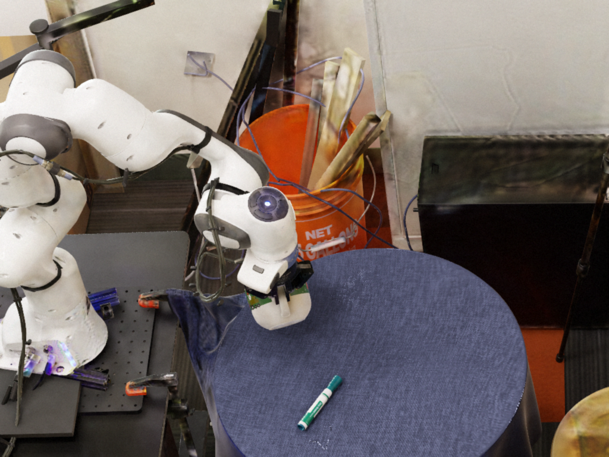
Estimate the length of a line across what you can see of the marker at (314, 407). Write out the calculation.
Real span: about 9.7 cm
Endpoints: (299, 428), (329, 389)
Span in pixels = sqrt((329 - 299)^2 + (428 - 389)^2) = 49 px
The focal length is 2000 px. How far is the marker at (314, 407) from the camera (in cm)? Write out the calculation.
Distance from the camera = focal length * real span / span in pixels = 2000 * 9.7 / 49 = 395.9 cm
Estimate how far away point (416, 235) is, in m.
4.891
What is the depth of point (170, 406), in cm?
383.8
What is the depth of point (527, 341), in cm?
476.0
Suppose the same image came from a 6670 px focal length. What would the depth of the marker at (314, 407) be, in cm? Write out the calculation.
Distance from the camera = focal length * real span / span in pixels = 6670 * 9.7 / 49 = 1320.4 cm
